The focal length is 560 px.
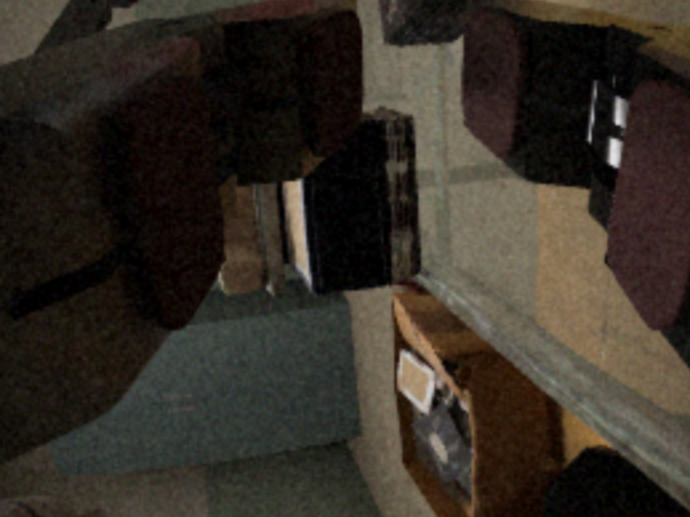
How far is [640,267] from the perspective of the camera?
6.5 cm

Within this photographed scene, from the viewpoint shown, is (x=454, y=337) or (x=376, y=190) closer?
(x=376, y=190)

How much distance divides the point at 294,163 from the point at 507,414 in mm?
1092

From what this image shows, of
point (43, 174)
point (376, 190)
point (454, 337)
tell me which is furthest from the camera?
point (454, 337)

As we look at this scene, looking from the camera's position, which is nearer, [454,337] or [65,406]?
[65,406]

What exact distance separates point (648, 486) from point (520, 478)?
0.677 metres

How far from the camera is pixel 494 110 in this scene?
112 millimetres

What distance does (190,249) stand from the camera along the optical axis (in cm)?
7.0

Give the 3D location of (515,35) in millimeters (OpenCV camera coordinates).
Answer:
(32, -42, 97)

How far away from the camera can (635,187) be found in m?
0.065

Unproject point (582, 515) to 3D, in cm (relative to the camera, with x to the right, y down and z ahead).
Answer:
(28.2, 33.2, 60.7)

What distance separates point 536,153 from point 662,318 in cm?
5.2

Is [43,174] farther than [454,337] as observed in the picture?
No

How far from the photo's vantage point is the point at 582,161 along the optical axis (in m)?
0.101

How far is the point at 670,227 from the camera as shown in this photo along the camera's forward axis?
0.187ft

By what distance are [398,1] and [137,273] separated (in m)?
0.371

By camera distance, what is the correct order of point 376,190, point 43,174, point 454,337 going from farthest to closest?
point 454,337 > point 376,190 > point 43,174

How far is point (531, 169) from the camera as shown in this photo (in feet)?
0.348

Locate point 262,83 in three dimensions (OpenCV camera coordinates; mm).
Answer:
(-16, -32, 101)

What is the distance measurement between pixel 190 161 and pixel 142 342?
0.075 ft

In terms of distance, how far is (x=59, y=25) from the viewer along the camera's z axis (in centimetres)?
30.8

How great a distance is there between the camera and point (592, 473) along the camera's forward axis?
0.577m

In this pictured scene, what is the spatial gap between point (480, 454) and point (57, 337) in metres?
1.128
